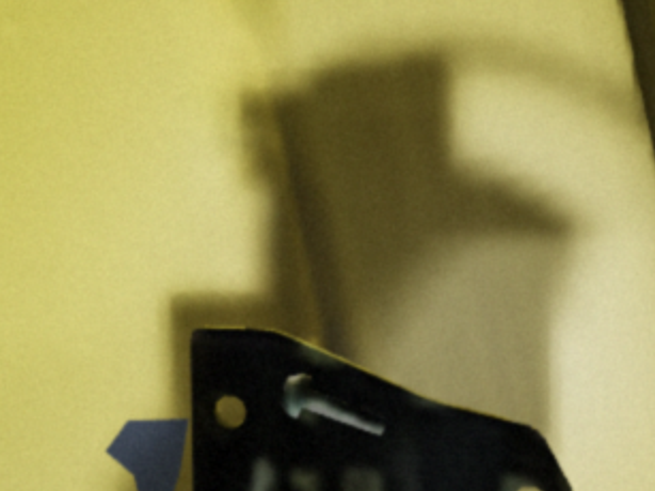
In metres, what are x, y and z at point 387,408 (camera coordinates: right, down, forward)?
(0.008, 0.021, 0.094)

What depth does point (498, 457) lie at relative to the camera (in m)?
0.09

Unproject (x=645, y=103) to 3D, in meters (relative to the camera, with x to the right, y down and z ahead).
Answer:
(0.087, -0.039, 0.203)

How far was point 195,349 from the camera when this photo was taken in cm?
9.6

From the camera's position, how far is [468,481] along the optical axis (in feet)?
0.30

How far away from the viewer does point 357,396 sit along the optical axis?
94 millimetres

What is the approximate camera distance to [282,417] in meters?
0.10

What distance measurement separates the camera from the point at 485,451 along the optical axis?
93mm

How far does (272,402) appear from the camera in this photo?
0.312ft

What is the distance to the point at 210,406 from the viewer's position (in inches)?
3.76

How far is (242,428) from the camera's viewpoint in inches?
3.75
